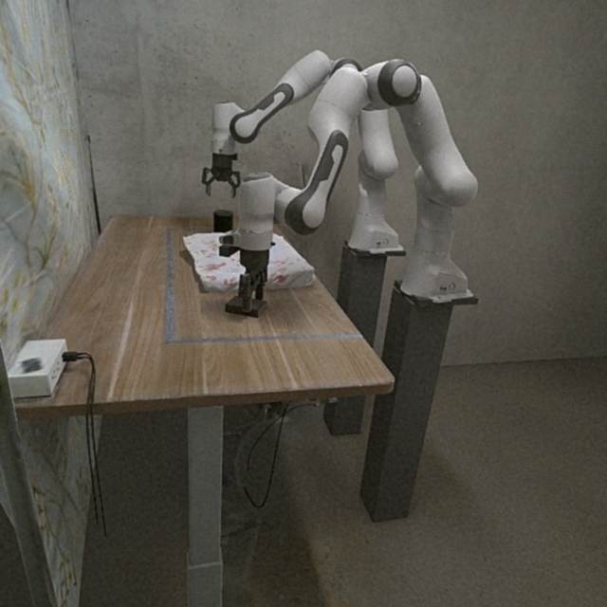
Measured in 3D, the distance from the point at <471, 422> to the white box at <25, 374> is 2.10 m.
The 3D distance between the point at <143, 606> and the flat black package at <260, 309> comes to 0.96 m.
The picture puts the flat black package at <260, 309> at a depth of 1.23 m.
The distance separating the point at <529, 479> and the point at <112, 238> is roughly 1.98 m.
